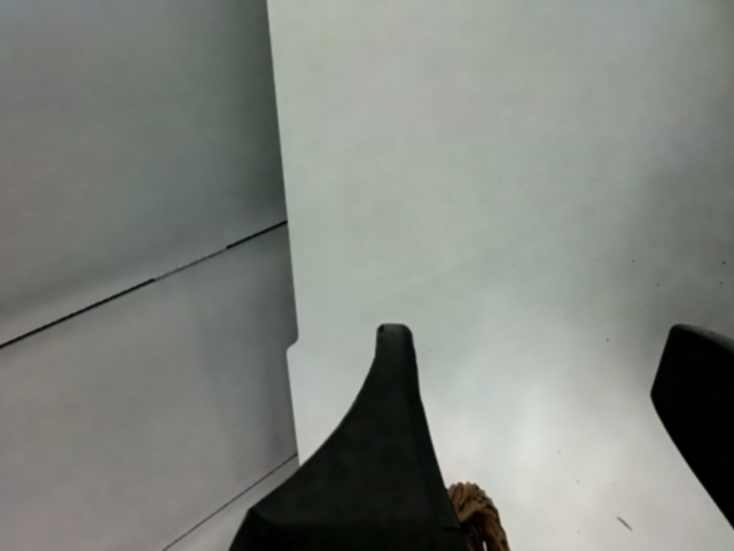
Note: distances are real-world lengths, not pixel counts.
<question>Based on this photo, what's the distance between pixel x=455, y=356 and pixel x=96, y=334?</question>
<answer>31.6 cm</answer>
<question>What's the 3D distance pixel x=505, y=335 to pixel x=476, y=280?</question>
<answer>3.9 cm</answer>
<question>What distance separates pixel x=455, y=356 from the camera?</question>
<answer>38.0 cm</answer>
